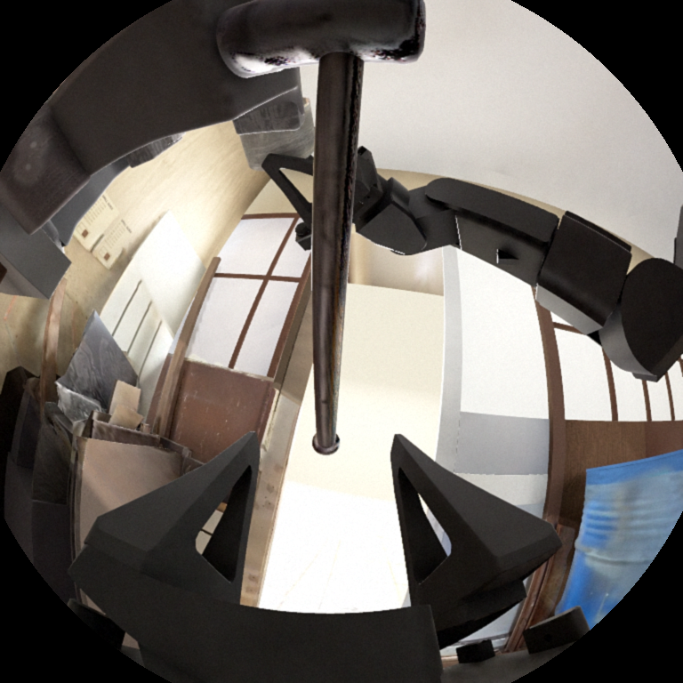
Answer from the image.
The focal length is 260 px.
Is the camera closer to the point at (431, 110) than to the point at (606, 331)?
No
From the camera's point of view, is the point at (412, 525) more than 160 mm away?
No
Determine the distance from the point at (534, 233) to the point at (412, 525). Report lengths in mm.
243 mm
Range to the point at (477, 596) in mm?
36 mm
